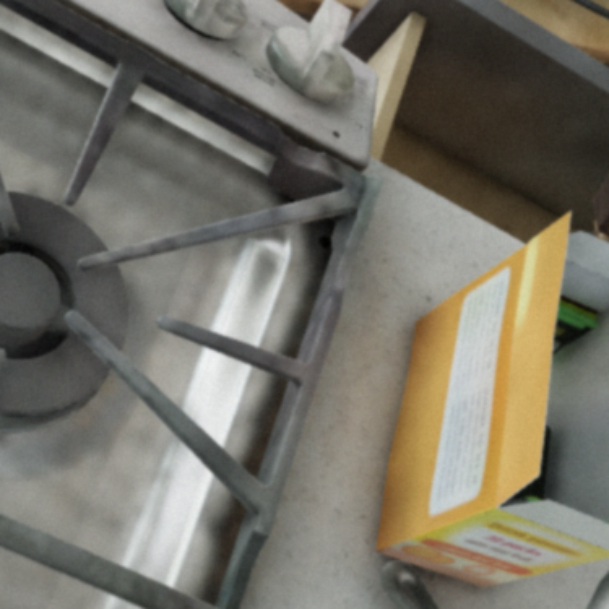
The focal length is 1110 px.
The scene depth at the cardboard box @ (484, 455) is 52 cm.
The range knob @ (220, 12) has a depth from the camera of 62 cm.
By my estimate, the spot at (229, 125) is 59 cm from the camera.
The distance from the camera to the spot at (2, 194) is 51 cm.
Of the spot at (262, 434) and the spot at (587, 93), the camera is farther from the spot at (587, 93).
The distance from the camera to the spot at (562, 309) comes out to 59 cm.
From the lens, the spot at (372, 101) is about 68 cm away.
